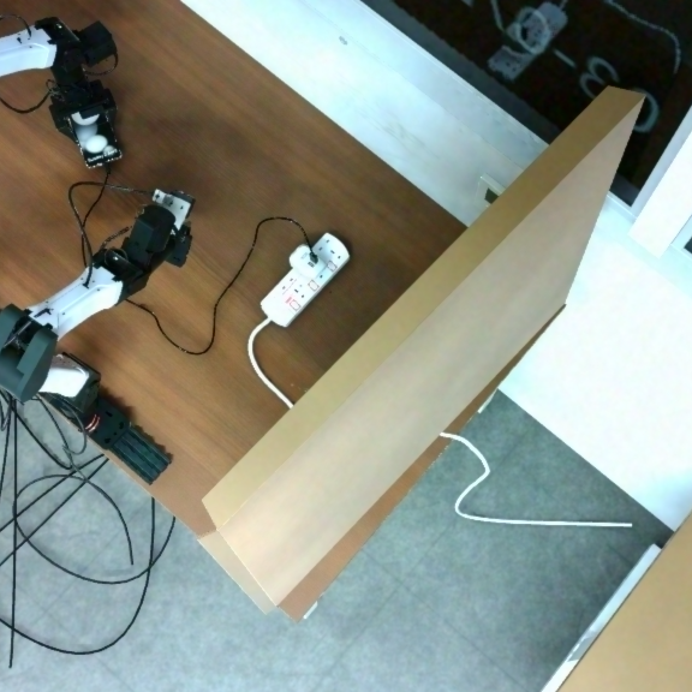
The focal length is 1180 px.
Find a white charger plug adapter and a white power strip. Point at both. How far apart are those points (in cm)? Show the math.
White charger plug adapter: pixel (305, 266), depth ≈ 226.5 cm
White power strip: pixel (294, 298), depth ≈ 228.0 cm
Difference in the image plane ≈ 6.6 cm
Depth difference = 228.0 − 226.5 = 1.5 cm
Total distance = √(difference in the image plane² + depth difference²) = √(6.6² + 1.5²) = 6.8 cm
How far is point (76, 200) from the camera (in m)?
2.343
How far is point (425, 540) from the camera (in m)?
2.919
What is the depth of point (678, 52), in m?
1.577
